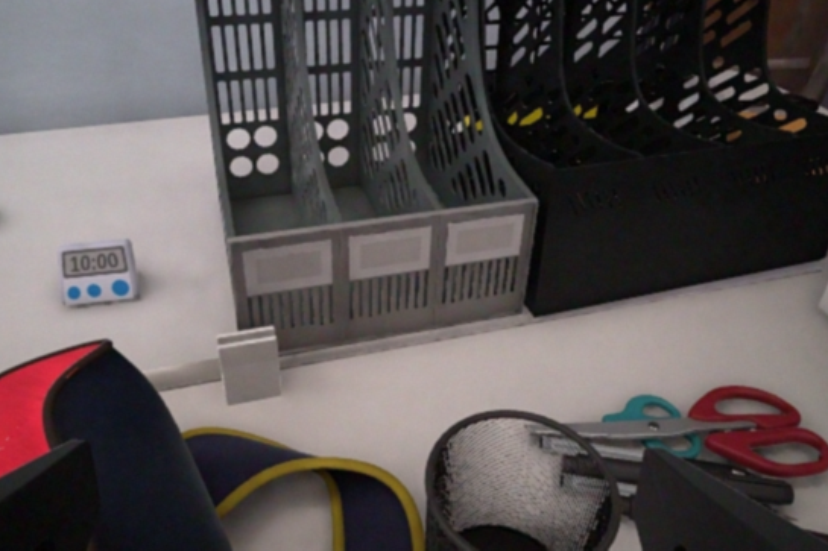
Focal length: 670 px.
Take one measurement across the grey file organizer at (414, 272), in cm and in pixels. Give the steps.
Real size: about 27.4 cm
Edges: (211, 129), (484, 90)
Size in pixels = sqrt((484 - 211)^2 + (129 - 90)^2) = 276 px
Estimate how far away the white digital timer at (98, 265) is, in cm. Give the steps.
Real size: about 5.2 cm
Edges: (96, 241), (102, 301)
Size in pixels = sqrt((102 - 96)^2 + (301 - 241)^2) = 60 px
Distance from the camera = focal length * real size / size in pixels = 670 * 5.2 / 60 = 58.1 cm
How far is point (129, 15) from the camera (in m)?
0.832
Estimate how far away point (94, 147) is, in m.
0.830
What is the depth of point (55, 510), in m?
0.096
